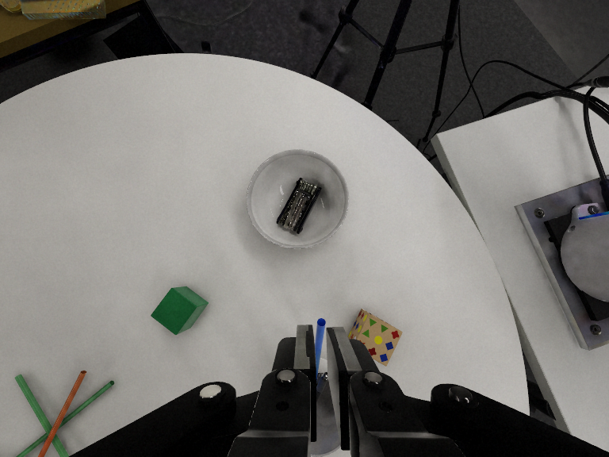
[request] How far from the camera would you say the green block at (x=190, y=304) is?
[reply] Approximately 37.4 centimeters.
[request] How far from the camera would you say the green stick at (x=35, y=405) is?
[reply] Approximately 38.4 centimeters.
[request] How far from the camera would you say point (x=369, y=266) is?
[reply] Approximately 43.2 centimeters.
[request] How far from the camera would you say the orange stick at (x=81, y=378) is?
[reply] Approximately 37.7 centimeters.
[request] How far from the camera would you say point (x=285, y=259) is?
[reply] Approximately 43.4 centimeters.
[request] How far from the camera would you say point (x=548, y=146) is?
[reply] Approximately 47.2 centimeters.
